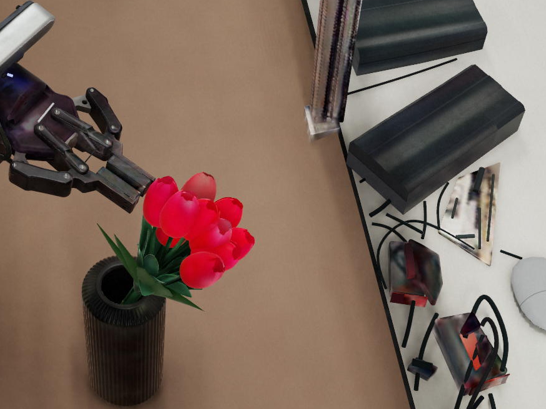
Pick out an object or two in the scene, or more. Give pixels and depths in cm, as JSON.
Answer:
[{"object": "grey mouse", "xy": [545, 303], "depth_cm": 133.5}, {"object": "red tulip bouquet", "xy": [181, 260], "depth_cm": 101.8}]

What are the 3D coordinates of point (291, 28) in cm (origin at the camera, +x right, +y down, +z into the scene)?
(3.2, -29.9, 168.5)

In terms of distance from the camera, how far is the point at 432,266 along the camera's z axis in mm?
1351

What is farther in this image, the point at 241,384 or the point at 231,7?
the point at 231,7

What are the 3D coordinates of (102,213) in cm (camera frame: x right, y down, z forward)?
(-24.2, 1.3, 141.3)

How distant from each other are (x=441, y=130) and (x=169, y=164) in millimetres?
409

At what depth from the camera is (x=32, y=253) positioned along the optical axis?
4.468 feet

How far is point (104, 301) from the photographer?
107.6 centimetres

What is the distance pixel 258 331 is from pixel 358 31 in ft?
1.892

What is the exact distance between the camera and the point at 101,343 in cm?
111.3

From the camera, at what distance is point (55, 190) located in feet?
3.154

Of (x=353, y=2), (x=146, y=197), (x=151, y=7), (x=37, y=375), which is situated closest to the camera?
(x=146, y=197)

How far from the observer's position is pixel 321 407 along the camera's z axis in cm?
124.2

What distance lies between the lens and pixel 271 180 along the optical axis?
58.02 inches

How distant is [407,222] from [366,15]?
0.408m

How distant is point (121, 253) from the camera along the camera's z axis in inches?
39.78

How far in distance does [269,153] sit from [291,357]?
0.356 metres

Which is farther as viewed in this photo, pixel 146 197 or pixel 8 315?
pixel 8 315
